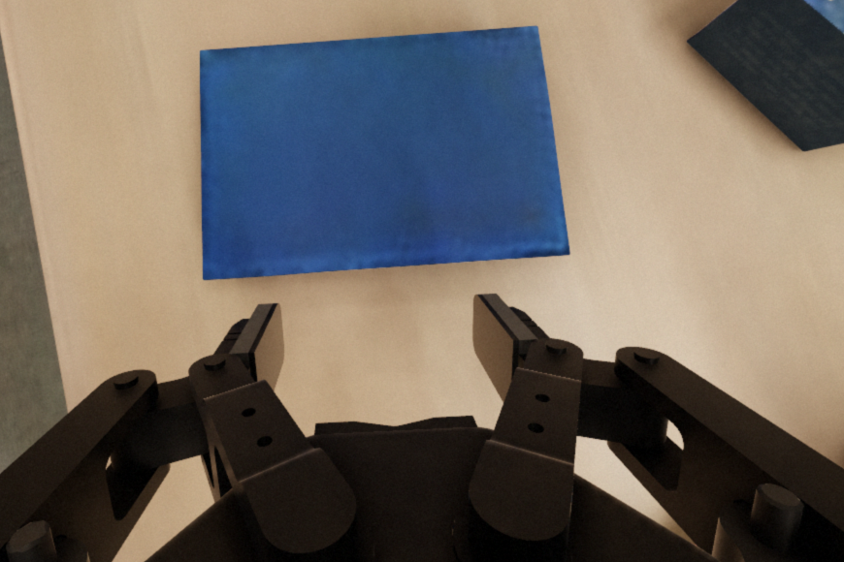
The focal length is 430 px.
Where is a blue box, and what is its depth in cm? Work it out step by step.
Pixel: (446, 115)
Edges: (201, 166), (554, 140)
Span in pixels = sqrt((554 - 201)^2 + (166 - 140)^2) = 354 px
Physical span: about 15.6 cm
Depth = focal length * physical span / span in pixels = 430 * 15.6 / 354 = 18.9 cm
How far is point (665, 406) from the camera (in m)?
0.086
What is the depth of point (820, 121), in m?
0.202
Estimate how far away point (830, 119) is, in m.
0.198
